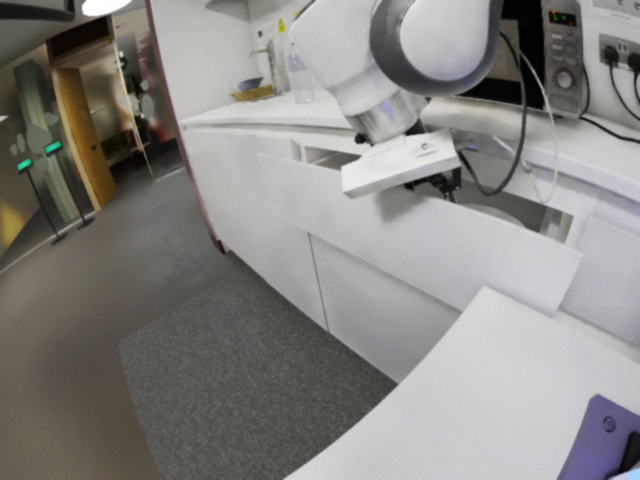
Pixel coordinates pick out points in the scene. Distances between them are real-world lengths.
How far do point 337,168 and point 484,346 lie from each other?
0.565 m

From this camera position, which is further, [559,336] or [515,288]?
[515,288]

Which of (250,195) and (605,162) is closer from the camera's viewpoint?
(605,162)

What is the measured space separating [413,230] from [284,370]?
2.979 ft

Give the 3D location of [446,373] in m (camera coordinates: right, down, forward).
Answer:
(0.116, 0.122, 0.220)

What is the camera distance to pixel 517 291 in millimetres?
266

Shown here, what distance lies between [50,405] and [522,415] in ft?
6.295

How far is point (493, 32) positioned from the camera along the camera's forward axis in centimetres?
13.6

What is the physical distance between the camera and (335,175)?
425 mm

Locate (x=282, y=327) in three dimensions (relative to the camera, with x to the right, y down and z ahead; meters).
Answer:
(-0.171, 0.398, 1.232)

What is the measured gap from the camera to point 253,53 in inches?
44.40

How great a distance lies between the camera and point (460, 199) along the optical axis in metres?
0.560

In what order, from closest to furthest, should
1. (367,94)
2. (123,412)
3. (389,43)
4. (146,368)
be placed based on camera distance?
(389,43) < (367,94) < (123,412) < (146,368)

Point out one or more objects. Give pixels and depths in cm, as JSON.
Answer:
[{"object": "white cabinet panel", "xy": [235, 224], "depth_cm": 129.5}]

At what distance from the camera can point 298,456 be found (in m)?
0.737

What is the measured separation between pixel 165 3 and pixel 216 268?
5.301 feet

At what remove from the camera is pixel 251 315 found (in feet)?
4.321

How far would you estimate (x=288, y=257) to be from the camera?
3.192 feet
